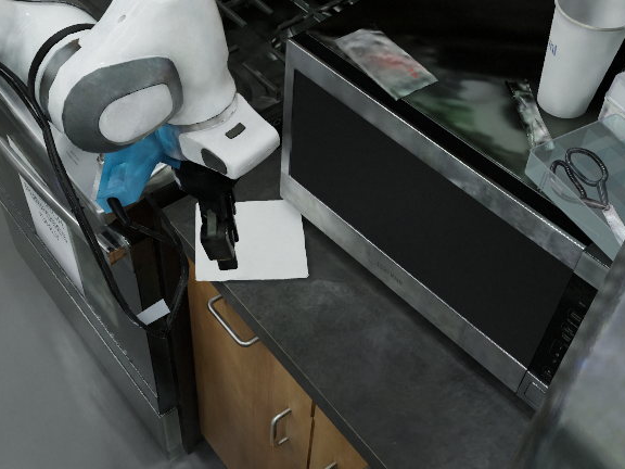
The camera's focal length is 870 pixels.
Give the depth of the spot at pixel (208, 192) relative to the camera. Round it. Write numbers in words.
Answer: eighty-eight centimetres
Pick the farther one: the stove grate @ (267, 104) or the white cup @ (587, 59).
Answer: the stove grate
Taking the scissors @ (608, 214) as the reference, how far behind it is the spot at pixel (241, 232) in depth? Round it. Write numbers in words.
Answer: thirty-nine centimetres
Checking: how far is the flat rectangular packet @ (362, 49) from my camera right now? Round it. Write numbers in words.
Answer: one hundred five centimetres
